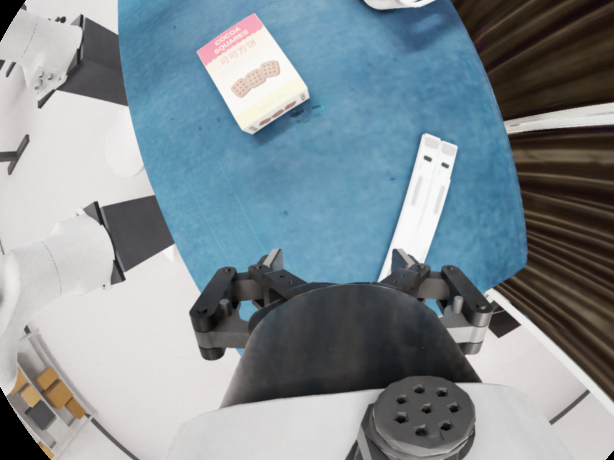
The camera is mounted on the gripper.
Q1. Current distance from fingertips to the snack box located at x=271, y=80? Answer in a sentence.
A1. The distance from the fingertips to the snack box located at x=271, y=80 is 24.0 centimeters.

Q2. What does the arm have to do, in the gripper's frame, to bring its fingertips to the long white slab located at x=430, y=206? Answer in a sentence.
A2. To land the fingertips on the long white slab, translate the gripper 14.5 centimeters to the right, 1.7 centimeters up and 16.4 centimeters forward.

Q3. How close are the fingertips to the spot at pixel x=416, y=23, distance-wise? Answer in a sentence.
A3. The spot at pixel x=416, y=23 sits 39.3 centimeters from the gripper's fingertips.

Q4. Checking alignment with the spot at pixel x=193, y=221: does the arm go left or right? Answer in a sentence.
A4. Relative to my fingers, the spot at pixel x=193, y=221 is on my left.

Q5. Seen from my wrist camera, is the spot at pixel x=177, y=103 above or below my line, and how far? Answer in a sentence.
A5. For the arm to point straight at the spot at pixel x=177, y=103, its up/down shift in the gripper's own frame is 18.7 centimeters up.

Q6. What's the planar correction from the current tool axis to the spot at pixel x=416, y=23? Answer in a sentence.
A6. To line the gripper up with the spot at pixel x=416, y=23 in its own frame, it should move 13.7 centimeters to the right and 32.2 centimeters up.

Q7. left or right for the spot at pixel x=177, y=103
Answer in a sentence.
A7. For alignment with the spot at pixel x=177, y=103, the direction of travel is left.

